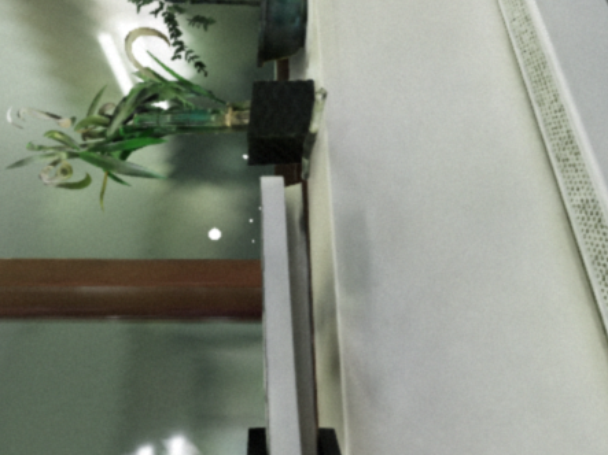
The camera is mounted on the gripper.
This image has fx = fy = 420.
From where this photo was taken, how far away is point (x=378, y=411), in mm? 281
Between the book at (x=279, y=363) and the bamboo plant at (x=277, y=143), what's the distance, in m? 0.315
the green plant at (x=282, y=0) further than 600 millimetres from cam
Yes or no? No.
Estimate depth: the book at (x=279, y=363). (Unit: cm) 14.6
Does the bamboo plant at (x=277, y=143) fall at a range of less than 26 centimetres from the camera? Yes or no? No.
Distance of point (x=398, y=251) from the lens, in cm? 32.7
